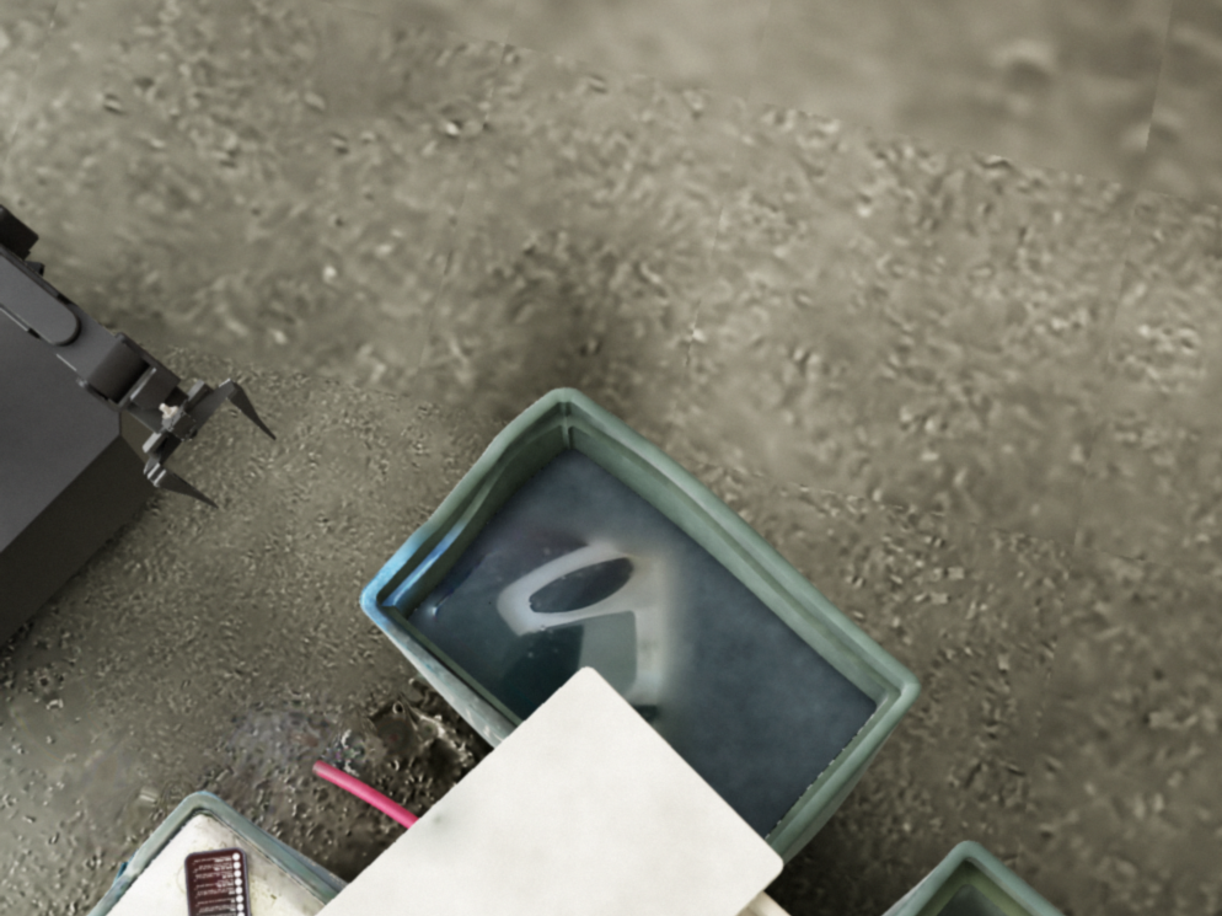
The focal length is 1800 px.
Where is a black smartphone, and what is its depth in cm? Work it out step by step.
Pixel: (220, 878)
Opposite edges: (188, 914), (250, 908)
Apparent size = sqrt((250 - 188)**2 + (914 - 908)**2) = 62 px
Real size ~ 7.3 cm
Depth = focal length * real size / apparent size = 1800 * 7.3 / 62 = 211.9 cm
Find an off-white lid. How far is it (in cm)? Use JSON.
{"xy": [530, 887], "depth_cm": 208.9}
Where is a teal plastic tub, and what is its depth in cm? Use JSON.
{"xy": [491, 478], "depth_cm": 232.8}
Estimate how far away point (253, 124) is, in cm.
283.6
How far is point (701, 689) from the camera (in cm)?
236.9
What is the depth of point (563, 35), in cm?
290.4
